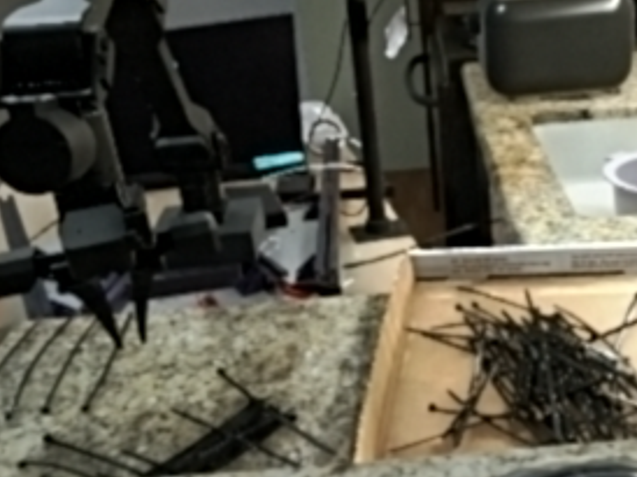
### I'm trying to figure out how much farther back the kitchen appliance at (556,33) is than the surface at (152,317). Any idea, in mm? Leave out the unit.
630

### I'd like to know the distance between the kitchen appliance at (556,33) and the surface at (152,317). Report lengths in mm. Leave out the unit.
1003

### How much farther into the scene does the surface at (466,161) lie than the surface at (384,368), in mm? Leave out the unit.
1417

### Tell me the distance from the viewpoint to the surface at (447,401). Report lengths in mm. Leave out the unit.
732

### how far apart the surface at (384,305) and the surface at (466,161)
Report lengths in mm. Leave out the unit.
1317

